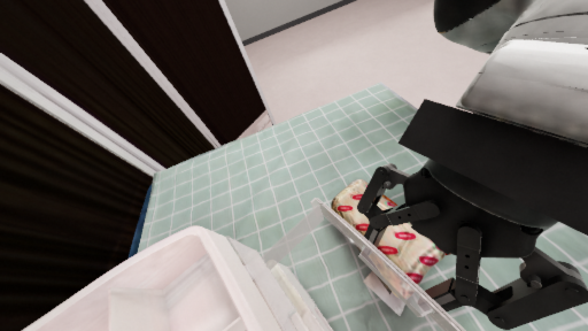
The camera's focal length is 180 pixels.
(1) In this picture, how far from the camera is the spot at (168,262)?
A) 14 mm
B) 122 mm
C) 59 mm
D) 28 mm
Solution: B
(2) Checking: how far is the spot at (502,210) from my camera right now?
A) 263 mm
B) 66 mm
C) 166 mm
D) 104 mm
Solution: D
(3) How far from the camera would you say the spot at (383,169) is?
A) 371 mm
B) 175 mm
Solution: B
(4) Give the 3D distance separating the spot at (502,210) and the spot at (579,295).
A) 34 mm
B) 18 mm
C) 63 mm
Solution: C
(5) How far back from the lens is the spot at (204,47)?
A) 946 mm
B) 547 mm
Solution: A
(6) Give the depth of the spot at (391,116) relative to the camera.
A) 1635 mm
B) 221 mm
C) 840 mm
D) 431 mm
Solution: D
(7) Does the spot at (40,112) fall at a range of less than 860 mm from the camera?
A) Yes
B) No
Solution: A
